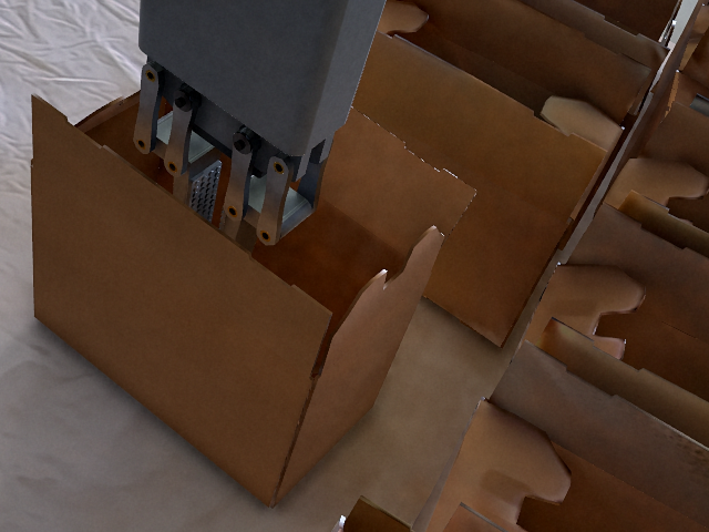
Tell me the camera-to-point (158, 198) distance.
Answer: 18.6 inches
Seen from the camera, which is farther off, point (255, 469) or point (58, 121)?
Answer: Point (255, 469)
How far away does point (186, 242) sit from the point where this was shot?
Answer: 18.9 inches
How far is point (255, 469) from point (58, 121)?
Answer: 8.5 inches
